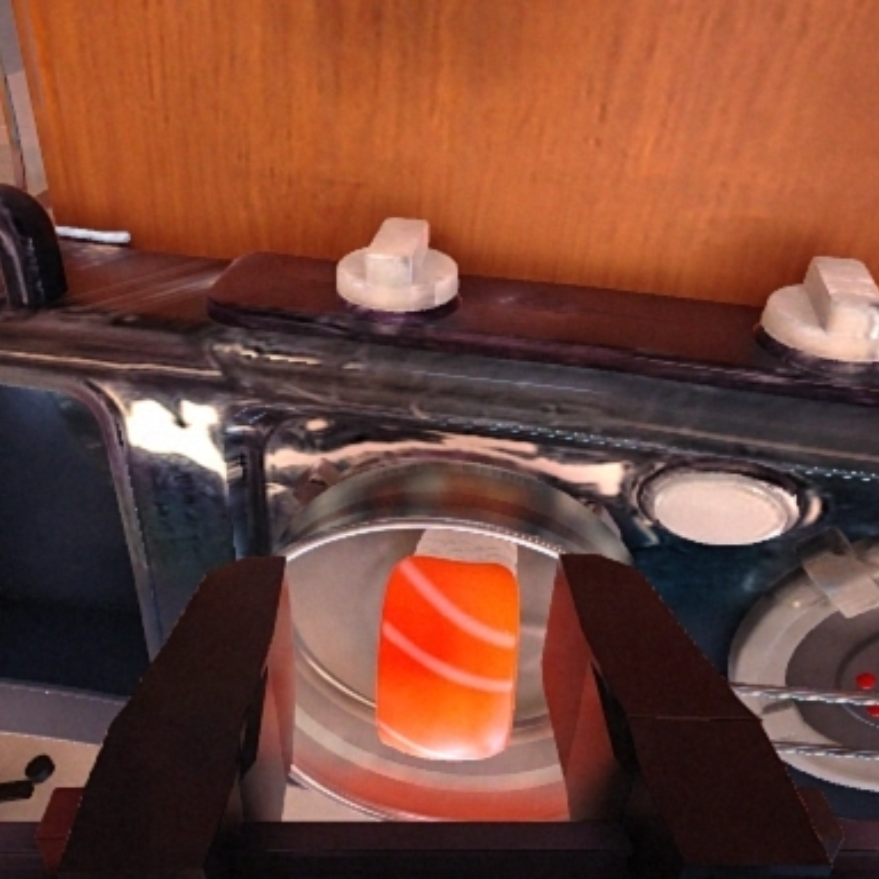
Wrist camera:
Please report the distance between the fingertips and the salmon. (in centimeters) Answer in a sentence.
The salmon is located 3.9 centimetres from the end effector's fingertips.
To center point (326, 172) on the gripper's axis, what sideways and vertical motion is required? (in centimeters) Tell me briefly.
Move 1.9 centimetres to the left and 4.0 centimetres up.
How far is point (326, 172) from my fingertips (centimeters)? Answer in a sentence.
The gap between the jaw tips and point (326, 172) is about 11.3 centimetres.
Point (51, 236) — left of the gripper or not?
Yes
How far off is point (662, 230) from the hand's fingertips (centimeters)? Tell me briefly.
Right now, point (662, 230) is 11.2 centimetres from the gripper tips.
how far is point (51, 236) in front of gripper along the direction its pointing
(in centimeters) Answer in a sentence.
For the fingertips to be even with point (51, 236), the arm must advance 8.2 centimetres.
